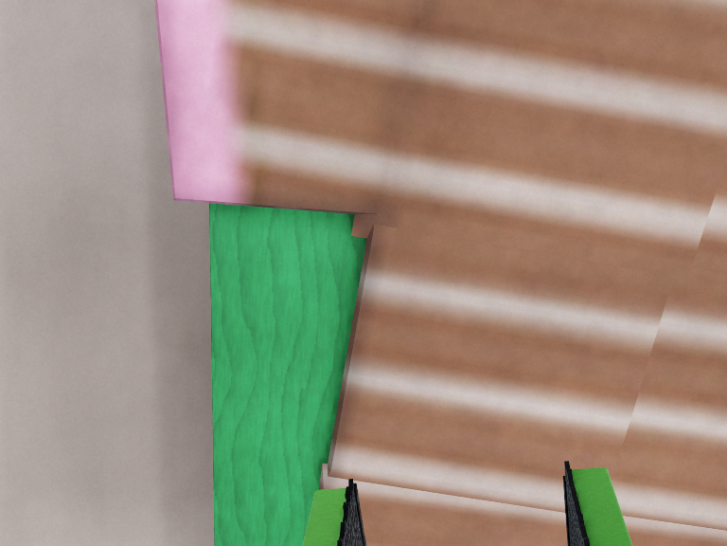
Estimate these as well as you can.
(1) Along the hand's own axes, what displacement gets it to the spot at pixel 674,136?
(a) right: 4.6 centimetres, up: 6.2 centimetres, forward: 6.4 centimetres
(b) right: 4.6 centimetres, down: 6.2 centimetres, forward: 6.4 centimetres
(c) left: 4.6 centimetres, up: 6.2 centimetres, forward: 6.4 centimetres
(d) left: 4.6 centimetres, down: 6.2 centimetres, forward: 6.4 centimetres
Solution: a
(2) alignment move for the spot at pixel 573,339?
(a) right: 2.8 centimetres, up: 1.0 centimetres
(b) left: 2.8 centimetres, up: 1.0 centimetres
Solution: a
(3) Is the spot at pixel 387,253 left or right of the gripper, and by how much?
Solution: left: 1.8 centimetres
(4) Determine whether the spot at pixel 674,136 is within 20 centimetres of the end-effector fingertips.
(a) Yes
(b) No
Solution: a
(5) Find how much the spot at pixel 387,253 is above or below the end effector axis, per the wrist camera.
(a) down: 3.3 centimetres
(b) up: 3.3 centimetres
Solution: b
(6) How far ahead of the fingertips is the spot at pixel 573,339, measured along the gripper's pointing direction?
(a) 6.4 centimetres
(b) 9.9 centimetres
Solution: a
